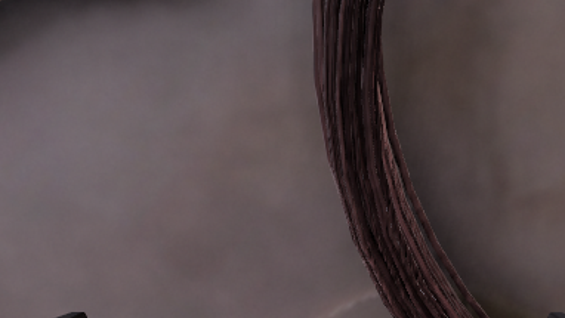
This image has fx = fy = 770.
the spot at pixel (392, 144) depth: 22 centimeters
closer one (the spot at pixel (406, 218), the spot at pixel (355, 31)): the spot at pixel (355, 31)
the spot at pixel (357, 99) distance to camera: 20 centimeters
